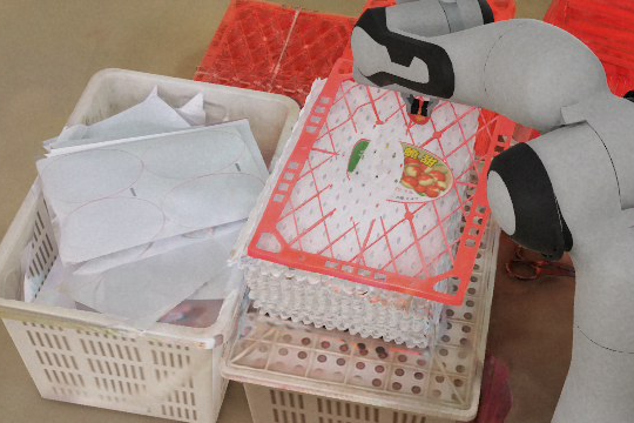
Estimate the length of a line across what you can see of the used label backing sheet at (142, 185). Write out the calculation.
Physical span: about 34.1 cm
Opposite edges: (48, 211), (260, 154)
Span in pixels = sqrt((260 - 48)^2 + (211 - 154)^2) = 220 px
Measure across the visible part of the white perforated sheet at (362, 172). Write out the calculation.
Physical span: about 13.0 cm
Opposite edges: (317, 184), (403, 162)
Span in pixels = sqrt((403 - 317)^2 + (184 - 162)^2) = 89 px
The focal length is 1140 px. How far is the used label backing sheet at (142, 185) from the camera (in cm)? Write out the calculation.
Depth = focal length * physical span / span in pixels = 1140 * 34.1 / 220 = 176.7 cm
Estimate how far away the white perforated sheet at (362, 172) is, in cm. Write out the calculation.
Depth = focal length * physical span / span in pixels = 1140 * 13.0 / 89 = 166.5 cm
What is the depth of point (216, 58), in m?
2.239
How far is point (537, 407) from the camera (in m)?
1.892
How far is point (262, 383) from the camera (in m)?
1.597
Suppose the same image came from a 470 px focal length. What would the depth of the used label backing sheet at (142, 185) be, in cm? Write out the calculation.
Depth = focal length * physical span / span in pixels = 470 * 34.1 / 220 = 72.8 cm
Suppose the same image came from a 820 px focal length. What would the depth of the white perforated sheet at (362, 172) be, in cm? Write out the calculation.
Depth = focal length * physical span / span in pixels = 820 * 13.0 / 89 = 119.8 cm
